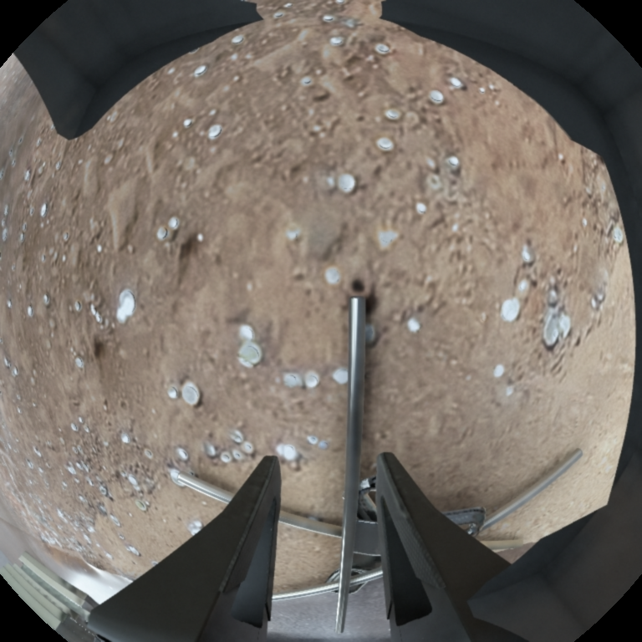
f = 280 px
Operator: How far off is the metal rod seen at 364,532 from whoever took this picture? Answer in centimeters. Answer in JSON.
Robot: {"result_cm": 12.1}
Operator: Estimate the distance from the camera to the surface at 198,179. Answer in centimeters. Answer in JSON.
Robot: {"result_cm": 11.9}
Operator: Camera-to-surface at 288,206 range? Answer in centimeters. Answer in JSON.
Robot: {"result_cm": 12.0}
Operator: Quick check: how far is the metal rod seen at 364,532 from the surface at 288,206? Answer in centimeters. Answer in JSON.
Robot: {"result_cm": 17.0}
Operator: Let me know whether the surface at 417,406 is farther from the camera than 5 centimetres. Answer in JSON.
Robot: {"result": true}
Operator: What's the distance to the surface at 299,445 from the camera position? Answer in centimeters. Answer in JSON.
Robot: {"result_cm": 13.6}
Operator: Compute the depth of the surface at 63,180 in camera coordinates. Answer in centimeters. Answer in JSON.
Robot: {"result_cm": 12.0}
